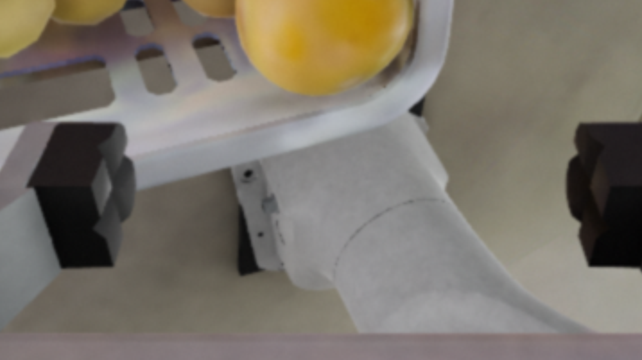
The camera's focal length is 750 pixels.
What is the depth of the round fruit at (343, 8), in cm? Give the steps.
Actual span ~ 6.3 cm
Edges: (237, 8), (413, 8)
Apparent span = 413 - 237 = 176 px
Depth = focal length * actual span / apparent span = 750 * 6.3 / 176 = 26.8 cm
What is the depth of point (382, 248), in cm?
52.0
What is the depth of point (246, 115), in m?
0.280
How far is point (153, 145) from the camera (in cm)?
26.6
